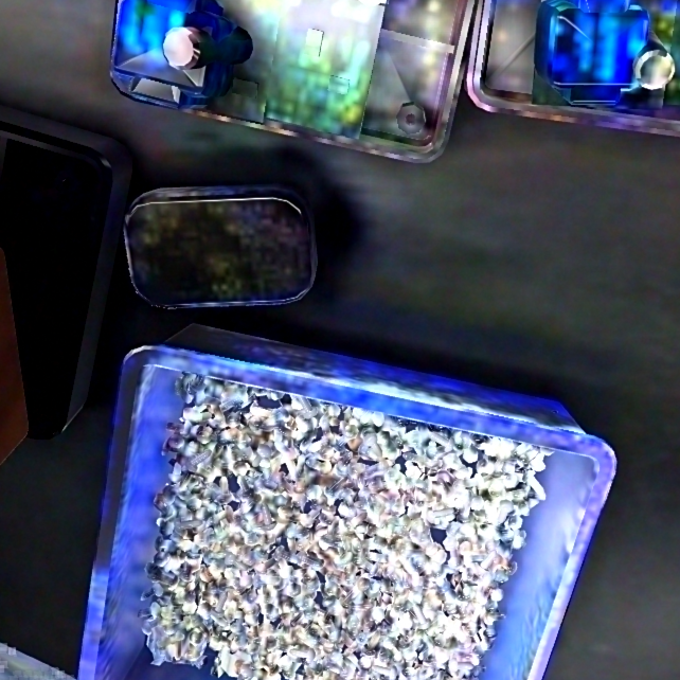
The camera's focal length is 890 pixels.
how much left or right till im lined up with the black rounded block located at x=235, y=264
Report lengths in cm.
Answer: Left: 4.0 cm
how much left or right till im lined up with the spot at x=138, y=520
Report lengths in cm.
Answer: Left: 6.6 cm
how much left or right till im lined up with the spot at x=418, y=100
Report lengths in cm.
Answer: Right: 0.3 cm
